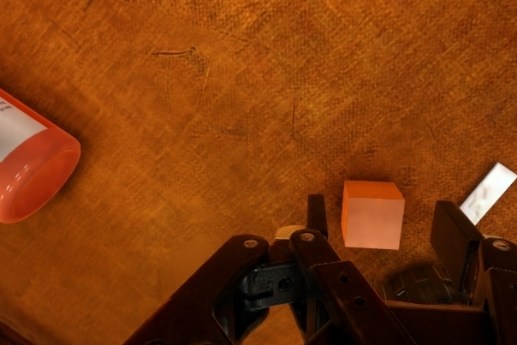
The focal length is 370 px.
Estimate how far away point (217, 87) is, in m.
0.184
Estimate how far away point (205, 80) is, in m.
0.183
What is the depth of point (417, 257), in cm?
20.4
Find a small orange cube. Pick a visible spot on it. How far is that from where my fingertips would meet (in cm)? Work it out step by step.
Where the fingertips would meet: pixel (374, 216), depth ≈ 16.8 cm
Small orange cube: pixel (383, 227), depth ≈ 17.2 cm
Ahead = object depth − fingertip depth = 17.2 − 16.8 = 0.4 cm
Right of the fingertips ≈ 0.5 cm
Down from the fingertips ≈ 0.6 cm
Straight-line distance = √(ahead² + right² + down²) = √(0.4² + 0.5² + 0.6²) = 0.9 cm
